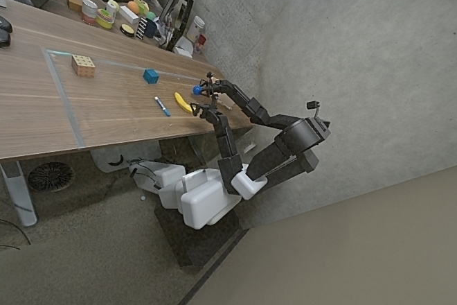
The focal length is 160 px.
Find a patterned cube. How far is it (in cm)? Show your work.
Position in the image: (86, 69)
Edge pixels: (81, 76), (84, 56)
Size in pixels = √((84 − 81)² + (76 − 56)²) = 20 px
Physical size ≈ 8.1 cm
Distance from the camera = focal length × physical size / size in pixels = 160 × 8.1 / 20 = 64.8 cm
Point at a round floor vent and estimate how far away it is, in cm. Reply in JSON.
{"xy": [43, 178], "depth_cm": 105.1}
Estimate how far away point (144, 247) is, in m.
1.208
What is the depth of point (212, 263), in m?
1.463
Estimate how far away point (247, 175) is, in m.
0.735
